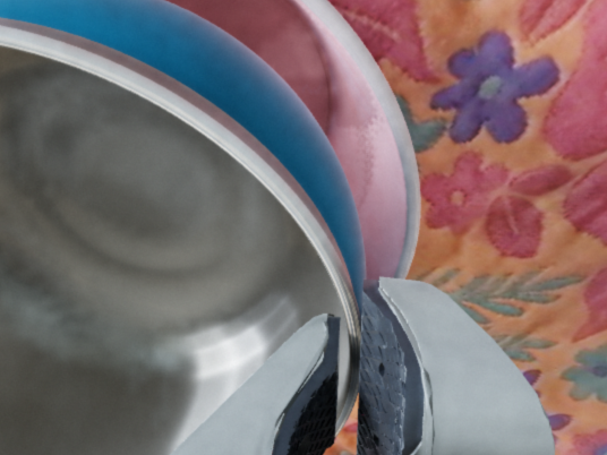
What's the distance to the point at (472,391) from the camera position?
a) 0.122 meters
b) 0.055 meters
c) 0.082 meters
c

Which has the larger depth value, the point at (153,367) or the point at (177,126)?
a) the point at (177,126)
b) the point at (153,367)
b

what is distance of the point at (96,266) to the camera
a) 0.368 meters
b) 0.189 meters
b

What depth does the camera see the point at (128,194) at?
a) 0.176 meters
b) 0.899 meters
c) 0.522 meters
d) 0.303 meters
a

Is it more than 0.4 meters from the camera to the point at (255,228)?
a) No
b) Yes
a

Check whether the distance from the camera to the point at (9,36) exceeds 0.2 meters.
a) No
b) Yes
a

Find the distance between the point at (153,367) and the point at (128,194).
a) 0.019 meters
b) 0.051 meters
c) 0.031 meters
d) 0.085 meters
b

